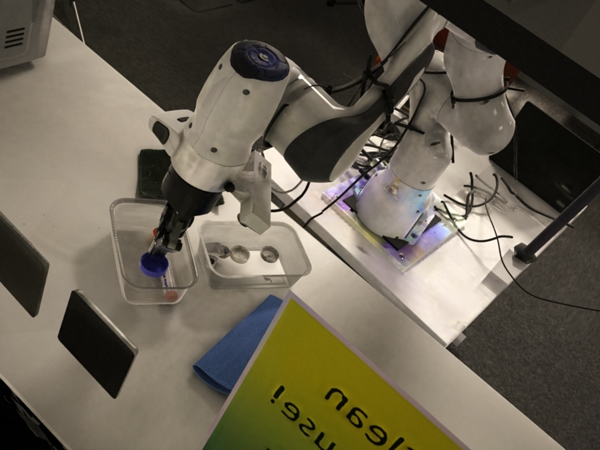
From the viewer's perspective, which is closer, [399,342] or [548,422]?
[399,342]

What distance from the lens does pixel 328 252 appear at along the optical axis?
121.4 cm

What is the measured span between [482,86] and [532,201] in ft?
2.536

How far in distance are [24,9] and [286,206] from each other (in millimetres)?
559

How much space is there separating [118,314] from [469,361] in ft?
5.905

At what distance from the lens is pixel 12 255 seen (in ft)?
2.257

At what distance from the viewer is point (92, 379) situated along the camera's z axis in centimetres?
87.1

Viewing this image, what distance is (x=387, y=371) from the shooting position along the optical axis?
107.0cm

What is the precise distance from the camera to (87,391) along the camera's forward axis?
2.814 ft

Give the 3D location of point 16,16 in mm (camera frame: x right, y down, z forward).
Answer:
(-469, -344, 1143)

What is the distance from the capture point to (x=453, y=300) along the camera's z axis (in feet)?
4.908

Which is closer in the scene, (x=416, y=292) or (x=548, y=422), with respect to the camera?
(x=416, y=292)

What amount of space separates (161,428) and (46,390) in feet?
0.480

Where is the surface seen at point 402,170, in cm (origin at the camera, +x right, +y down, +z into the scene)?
(21.4, -11.3, 144.5)

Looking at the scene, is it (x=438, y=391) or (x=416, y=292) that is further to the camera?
(x=416, y=292)

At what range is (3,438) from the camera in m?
0.891

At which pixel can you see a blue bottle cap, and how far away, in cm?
(146,264), 97.3 cm

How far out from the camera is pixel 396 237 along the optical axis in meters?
1.542
